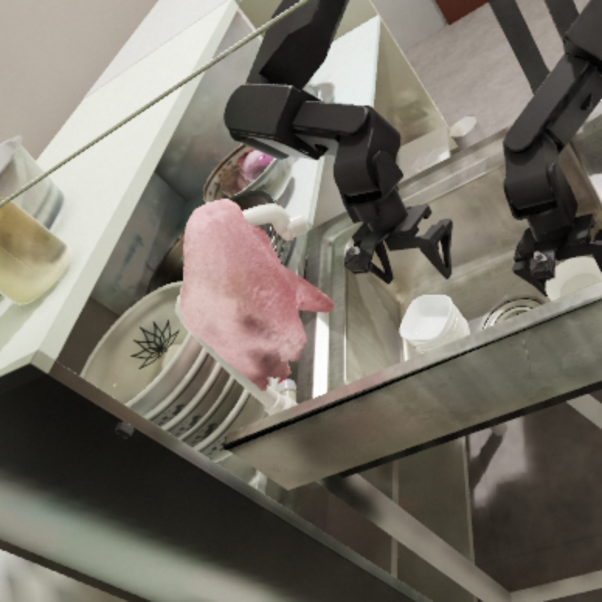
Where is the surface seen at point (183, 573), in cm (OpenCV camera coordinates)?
(-17.0, 40.4, 98.2)

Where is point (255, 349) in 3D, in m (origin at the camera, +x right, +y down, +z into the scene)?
(-0.047, 0.051, 0.672)

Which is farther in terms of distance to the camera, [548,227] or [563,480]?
[563,480]

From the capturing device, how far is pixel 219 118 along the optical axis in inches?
53.27

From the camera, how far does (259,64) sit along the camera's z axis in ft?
3.209

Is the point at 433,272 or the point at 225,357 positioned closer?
the point at 225,357

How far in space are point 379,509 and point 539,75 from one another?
0.906 m

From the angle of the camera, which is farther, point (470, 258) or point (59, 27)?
point (59, 27)

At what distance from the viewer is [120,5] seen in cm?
169.0

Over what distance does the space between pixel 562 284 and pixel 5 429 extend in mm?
757

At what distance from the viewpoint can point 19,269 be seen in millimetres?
665

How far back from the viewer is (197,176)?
148.5 cm

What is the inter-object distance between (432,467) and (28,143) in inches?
42.56

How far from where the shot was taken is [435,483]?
1.349m

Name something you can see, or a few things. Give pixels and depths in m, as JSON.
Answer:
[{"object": "white tap spout", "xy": [298, 225], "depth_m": 0.673}, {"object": "patterned dish", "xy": [221, 408], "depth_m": 0.776}, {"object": "pink towel", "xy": [245, 309], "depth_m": 0.648}]

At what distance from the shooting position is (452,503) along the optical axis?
129.6 centimetres

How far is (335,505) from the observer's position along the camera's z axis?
1.109m

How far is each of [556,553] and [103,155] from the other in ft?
3.750
